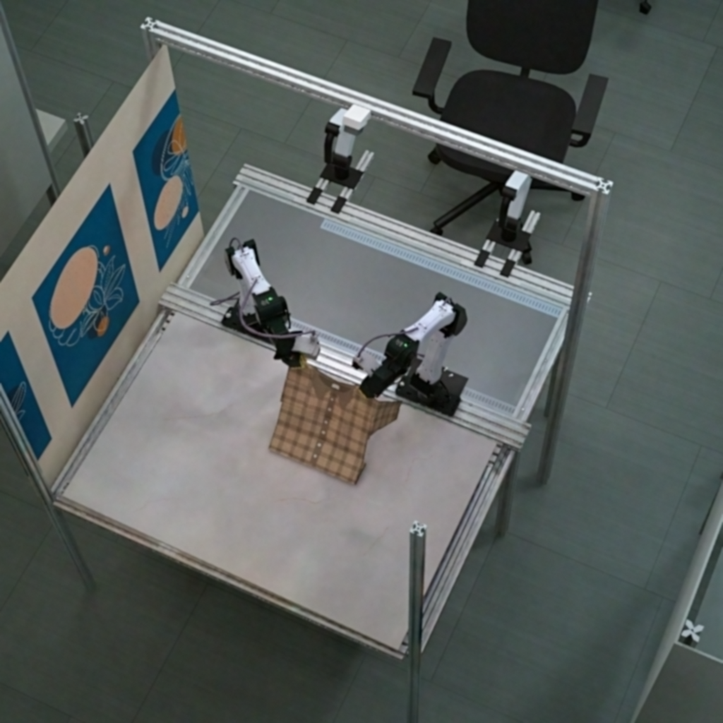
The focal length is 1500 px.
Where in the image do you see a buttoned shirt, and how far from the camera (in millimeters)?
[345, 422], 4451 millimeters

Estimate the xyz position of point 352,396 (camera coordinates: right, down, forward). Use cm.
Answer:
(-2.6, 10.2, 439.8)

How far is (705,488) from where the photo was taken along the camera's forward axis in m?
5.297

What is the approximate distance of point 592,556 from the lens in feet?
16.999

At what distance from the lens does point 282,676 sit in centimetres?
499.1

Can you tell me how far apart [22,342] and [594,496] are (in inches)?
87.04

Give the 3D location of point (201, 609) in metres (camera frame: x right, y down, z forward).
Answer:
(-0.545, 0.846, 5.112)

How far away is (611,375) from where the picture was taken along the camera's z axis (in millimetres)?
5527

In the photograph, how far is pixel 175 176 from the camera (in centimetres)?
458.0

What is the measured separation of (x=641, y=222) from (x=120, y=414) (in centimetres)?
232.0

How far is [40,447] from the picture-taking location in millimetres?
4388

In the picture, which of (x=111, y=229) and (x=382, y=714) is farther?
(x=382, y=714)

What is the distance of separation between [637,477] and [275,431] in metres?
1.477

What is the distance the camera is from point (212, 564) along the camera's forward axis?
4.380 meters

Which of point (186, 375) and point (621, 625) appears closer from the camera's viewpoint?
point (186, 375)

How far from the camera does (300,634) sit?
506.2 centimetres

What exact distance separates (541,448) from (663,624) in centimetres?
75.9

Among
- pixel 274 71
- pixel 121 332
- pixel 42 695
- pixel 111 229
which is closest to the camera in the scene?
pixel 274 71
